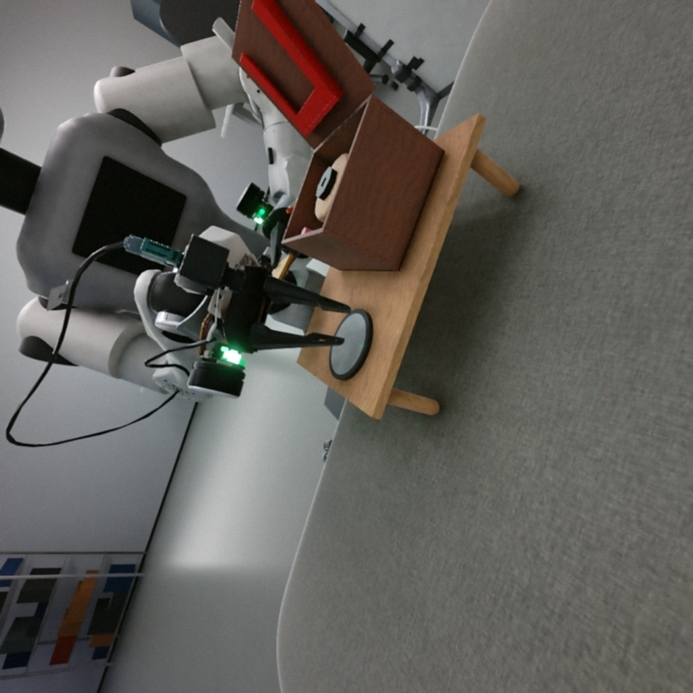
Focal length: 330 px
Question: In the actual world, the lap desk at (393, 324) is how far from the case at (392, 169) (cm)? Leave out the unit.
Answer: 12.2

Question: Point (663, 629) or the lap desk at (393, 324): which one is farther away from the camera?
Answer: lap desk at (393, 324)

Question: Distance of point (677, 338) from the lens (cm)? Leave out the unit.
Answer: 18.3

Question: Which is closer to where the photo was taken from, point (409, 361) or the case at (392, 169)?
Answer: case at (392, 169)

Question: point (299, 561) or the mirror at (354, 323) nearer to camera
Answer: mirror at (354, 323)

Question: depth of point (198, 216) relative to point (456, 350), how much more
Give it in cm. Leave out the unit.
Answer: 17.7

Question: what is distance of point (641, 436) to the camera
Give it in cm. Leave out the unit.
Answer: 18.4

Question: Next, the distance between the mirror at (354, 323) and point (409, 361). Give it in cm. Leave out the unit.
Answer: 8.8

